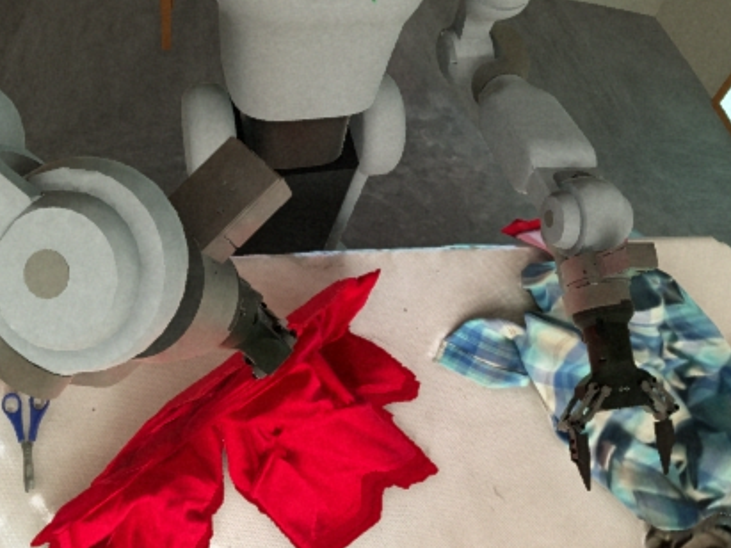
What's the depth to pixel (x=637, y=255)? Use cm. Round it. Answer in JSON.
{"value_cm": 61}

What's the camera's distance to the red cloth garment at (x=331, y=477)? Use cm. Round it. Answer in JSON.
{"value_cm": 70}

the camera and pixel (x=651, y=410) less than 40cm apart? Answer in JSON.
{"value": false}

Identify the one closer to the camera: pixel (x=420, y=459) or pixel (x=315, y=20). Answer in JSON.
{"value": "pixel (x=315, y=20)"}

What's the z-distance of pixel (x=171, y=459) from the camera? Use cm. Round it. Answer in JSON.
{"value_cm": 67}

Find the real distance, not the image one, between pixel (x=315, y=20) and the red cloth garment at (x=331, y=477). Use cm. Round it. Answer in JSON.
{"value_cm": 47}

